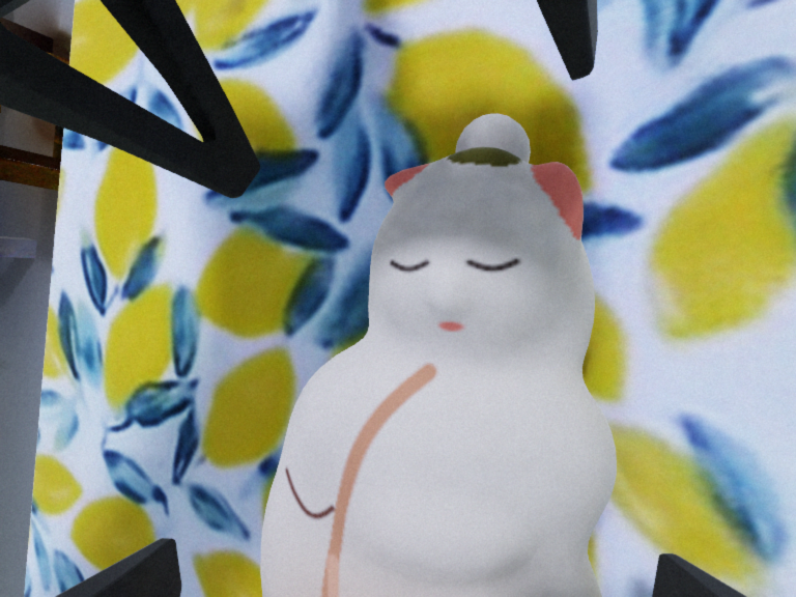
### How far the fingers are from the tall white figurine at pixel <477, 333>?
2.0 inches.

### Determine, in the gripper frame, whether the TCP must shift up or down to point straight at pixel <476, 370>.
Up.

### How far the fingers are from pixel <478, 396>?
1.5 inches.

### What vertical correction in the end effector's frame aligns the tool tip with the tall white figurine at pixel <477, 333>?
Up 1.8 inches.

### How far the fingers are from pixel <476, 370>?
1.7 inches.

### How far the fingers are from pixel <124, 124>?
4.6 inches.

